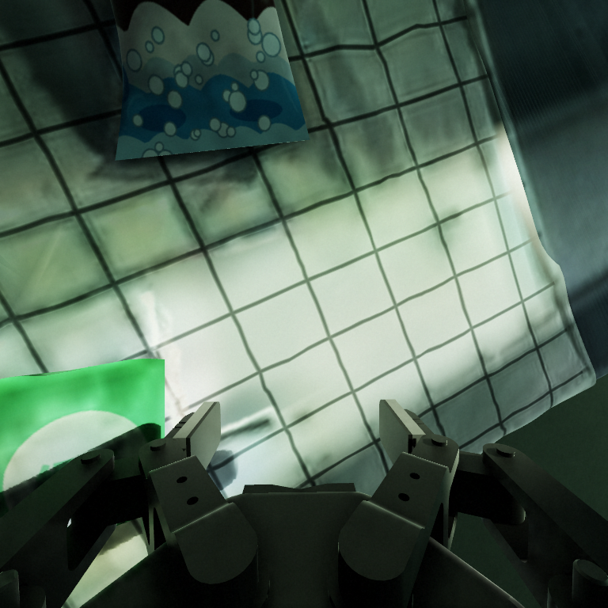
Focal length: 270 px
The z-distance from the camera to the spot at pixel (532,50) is 19.2cm.
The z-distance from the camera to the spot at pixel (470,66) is 18.0cm.
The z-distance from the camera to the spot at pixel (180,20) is 12.0cm.
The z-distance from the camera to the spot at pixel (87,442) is 13.7cm.
